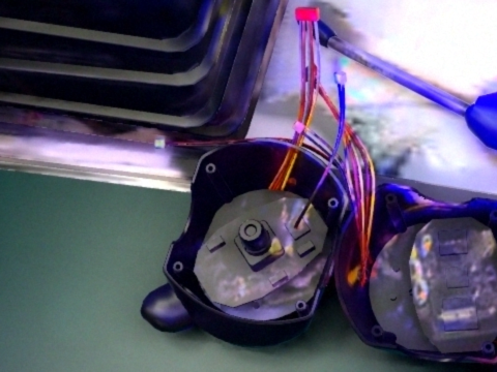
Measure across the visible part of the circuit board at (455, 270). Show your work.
Real span ≈ 6.3 cm
Opposite edges: (451, 218), (463, 352)
Apparent span = √((463 - 451)² + (352 - 218)²) = 135 px
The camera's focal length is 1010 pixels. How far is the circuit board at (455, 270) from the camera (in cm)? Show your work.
Distance = focal length × real span / apparent span = 1010 × 6.3 / 135 = 47.1 cm
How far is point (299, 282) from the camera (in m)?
0.477
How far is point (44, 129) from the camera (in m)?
0.545
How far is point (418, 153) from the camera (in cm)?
50.5
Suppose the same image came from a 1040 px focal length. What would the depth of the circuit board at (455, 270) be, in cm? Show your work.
Distance = focal length × real span / apparent span = 1040 × 6.3 / 135 = 48.5 cm
